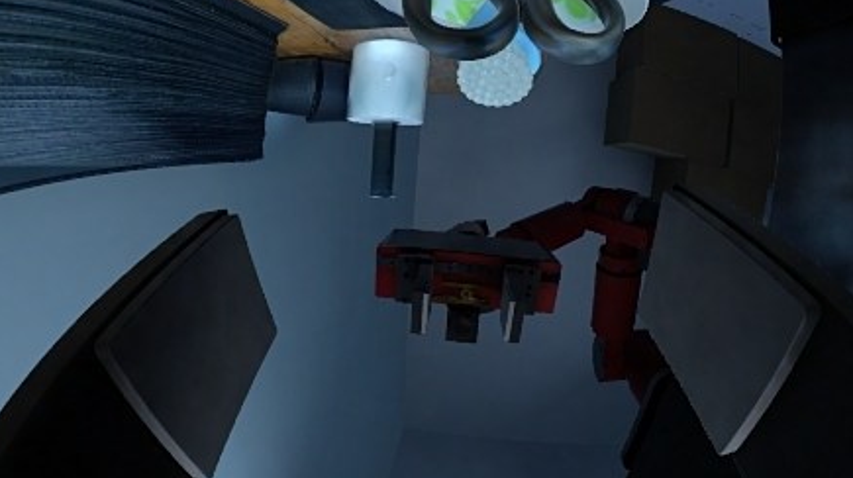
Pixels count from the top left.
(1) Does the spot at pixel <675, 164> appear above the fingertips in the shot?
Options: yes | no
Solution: yes
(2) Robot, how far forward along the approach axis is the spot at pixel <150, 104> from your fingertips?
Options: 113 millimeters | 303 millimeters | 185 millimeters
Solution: 185 millimeters
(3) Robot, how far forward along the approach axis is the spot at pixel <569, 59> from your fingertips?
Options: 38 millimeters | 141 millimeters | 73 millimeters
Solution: 38 millimeters
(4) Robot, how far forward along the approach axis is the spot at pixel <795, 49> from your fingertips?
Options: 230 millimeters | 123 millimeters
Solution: 230 millimeters
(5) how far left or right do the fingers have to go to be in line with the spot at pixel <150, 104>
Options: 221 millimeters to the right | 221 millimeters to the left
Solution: 221 millimeters to the left
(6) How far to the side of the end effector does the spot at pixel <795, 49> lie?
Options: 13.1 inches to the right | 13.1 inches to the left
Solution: 13.1 inches to the right
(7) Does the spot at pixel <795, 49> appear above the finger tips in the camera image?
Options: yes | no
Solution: yes
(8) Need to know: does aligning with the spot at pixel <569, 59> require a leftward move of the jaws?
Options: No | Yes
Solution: No
